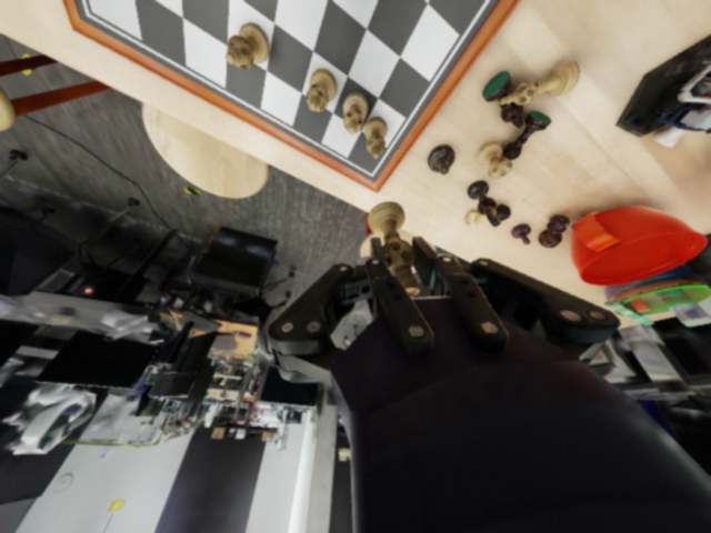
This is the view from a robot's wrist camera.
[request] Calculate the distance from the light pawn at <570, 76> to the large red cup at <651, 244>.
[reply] 37.3 cm.
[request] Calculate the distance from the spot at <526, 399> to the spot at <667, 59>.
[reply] 41.9 cm.
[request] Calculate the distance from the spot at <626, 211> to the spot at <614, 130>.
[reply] 14.8 cm.
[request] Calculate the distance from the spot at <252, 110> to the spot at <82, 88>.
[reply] 109.3 cm.
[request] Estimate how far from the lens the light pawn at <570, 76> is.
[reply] 21.9 cm.
